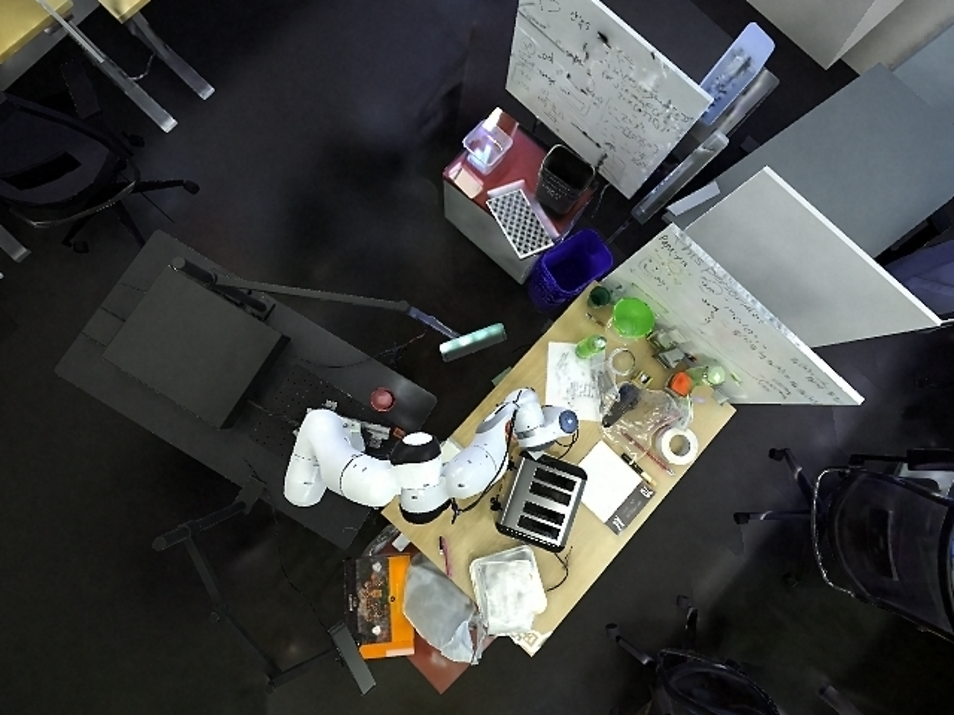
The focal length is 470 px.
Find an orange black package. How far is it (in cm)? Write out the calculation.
Location: (374, 608)
Edge pixels: (377, 555), (381, 656)
Size in the image = sqrt((381 - 377)^2 + (656 - 555)^2) = 101 px
Actual size ≈ 36.4 cm
Distance = focal length * actual size / size in the image = 470 * 36.4 / 101 = 169.4 cm
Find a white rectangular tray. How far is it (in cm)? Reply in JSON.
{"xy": [528, 553], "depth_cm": 162.3}
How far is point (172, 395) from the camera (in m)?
1.55
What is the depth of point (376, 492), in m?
1.04
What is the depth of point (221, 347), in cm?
157.5
